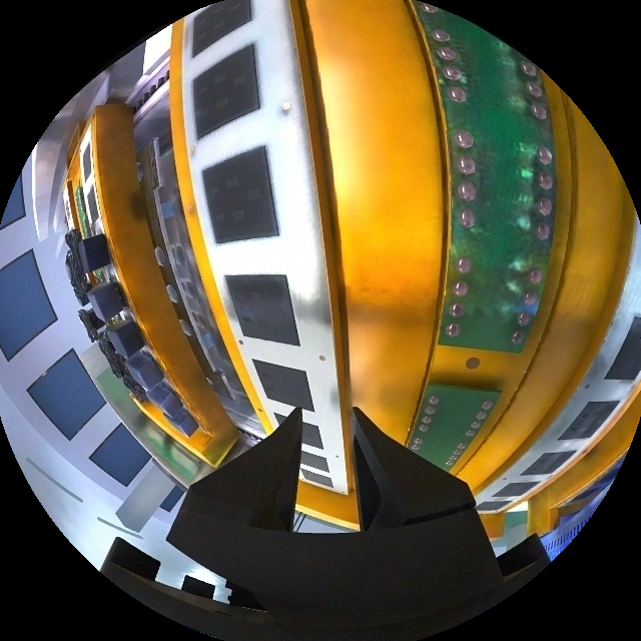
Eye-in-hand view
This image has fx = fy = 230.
Q: At what distance from the camera does the filled yellow test board at [126, 294] appear (metres)? Answer in JSON.
A: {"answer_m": 0.195}
Q: Give me the depth of the spot at pixel [340, 297]. Use metres. Answer in JSON.
A: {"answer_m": 0.108}
Q: Range to the spot at pixel [404, 102] (metres)? Answer in JSON.
A: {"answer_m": 0.053}
Q: i need the depth for the spot at pixel [432, 183]
Use metres. Answer in JSON.
A: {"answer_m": 0.067}
Q: Depth reading at the spot at pixel [491, 382] (metres)? Answer in JSON.
A: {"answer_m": 0.096}
Q: What's the distance to the spot at pixel [383, 257] from the camera position (metres)? Answer in JSON.
A: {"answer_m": 0.090}
Q: The filled yellow test board at [126, 294] from the spot at pixel [404, 102], distance (metres)? Answer in JSON.
A: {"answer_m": 0.292}
Q: Please report the distance between the lens and the spot at pixel [369, 129]. Use metres. Answer in JSON.
A: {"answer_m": 0.064}
